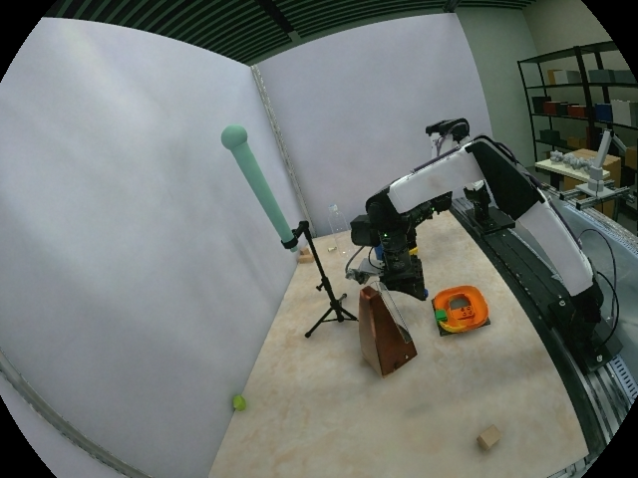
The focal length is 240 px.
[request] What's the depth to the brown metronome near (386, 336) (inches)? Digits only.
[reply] 16.5
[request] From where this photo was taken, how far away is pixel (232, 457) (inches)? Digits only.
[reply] 13.4
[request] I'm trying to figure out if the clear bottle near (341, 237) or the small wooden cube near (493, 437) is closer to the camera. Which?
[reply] small wooden cube
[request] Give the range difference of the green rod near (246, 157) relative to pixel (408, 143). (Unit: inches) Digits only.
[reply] -25.2
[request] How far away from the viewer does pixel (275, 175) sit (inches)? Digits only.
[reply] 40.3
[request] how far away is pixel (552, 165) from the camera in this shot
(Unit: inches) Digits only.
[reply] 49.5
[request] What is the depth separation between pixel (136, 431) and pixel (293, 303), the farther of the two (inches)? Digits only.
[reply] 22.7
